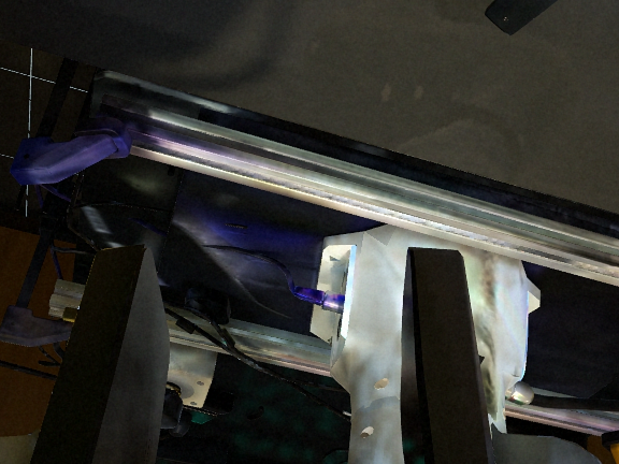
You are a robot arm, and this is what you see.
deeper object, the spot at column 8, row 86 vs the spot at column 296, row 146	spot at column 8, row 86
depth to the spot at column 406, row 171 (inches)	24.9
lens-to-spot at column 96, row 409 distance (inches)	3.6
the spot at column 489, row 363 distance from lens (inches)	23.9
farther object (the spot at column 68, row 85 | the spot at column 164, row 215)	spot at column 164, row 215
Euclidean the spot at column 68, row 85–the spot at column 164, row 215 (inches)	6.0
